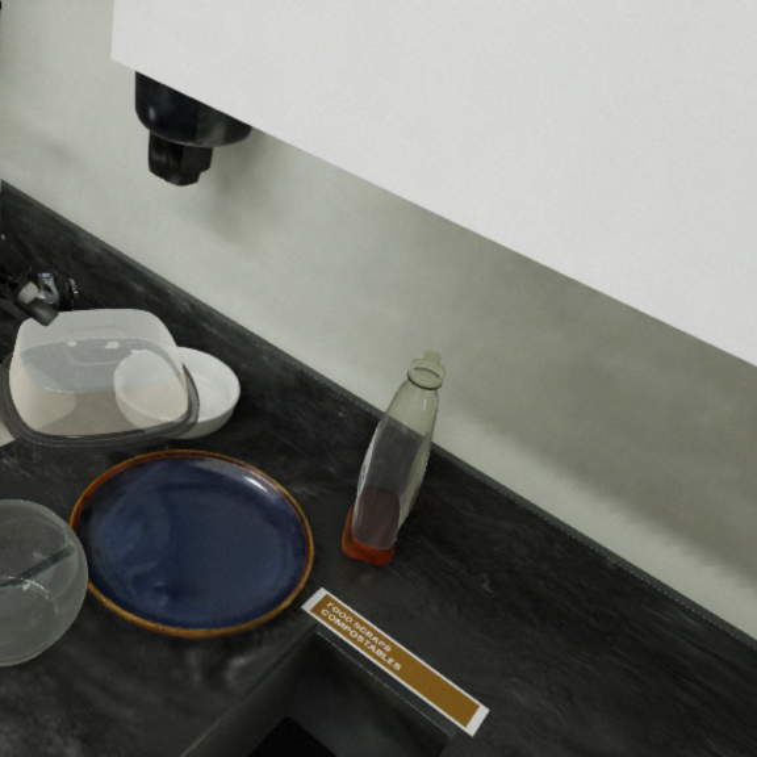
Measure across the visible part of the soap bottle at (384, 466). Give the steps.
Real size ≈ 5.7 cm
Opposite edges: (364, 459), (421, 479)
Size in the image = √((421 − 364)² + (479 − 459)²) = 60 px
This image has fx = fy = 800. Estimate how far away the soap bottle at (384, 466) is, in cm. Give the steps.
Depth = focal length × real size / size in the image = 800 × 5.7 / 60 = 76.0 cm
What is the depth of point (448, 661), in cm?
71.8
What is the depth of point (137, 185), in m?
0.93
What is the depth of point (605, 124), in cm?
28.8
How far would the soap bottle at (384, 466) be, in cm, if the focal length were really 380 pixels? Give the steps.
Depth = focal length × real size / size in the image = 380 × 5.7 / 60 = 36.1 cm
